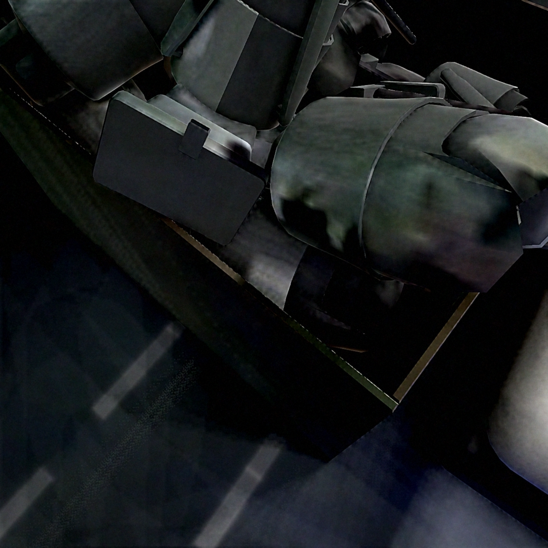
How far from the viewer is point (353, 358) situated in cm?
34.4

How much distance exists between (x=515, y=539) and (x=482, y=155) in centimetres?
40.8

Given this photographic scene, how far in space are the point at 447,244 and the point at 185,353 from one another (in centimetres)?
37.3

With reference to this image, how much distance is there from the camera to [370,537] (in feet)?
1.283

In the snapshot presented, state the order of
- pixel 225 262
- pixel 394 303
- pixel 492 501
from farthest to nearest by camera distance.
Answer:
pixel 492 501 > pixel 225 262 > pixel 394 303

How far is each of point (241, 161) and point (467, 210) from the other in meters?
0.120

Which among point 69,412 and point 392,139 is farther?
point 69,412

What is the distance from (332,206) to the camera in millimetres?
206

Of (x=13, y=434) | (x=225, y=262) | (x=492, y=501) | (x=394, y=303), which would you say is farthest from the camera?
(x=13, y=434)

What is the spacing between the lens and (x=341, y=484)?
413mm

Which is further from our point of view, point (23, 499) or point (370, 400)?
point (23, 499)

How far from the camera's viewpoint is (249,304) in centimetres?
24.2

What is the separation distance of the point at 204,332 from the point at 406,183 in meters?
0.298

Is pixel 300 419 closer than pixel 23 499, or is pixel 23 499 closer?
pixel 300 419

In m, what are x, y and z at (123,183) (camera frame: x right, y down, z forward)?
(-0.089, -0.054, 0.241)

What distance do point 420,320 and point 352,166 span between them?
0.213 metres

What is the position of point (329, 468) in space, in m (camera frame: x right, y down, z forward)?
(0.057, 0.202, 0.421)

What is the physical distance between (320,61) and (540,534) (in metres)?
0.439

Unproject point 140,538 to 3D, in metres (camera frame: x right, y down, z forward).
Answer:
(-0.128, 0.255, 0.390)

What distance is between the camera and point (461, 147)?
16.8 cm

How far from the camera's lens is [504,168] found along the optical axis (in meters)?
0.157

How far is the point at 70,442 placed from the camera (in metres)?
0.433

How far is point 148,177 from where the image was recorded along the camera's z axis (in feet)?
0.774
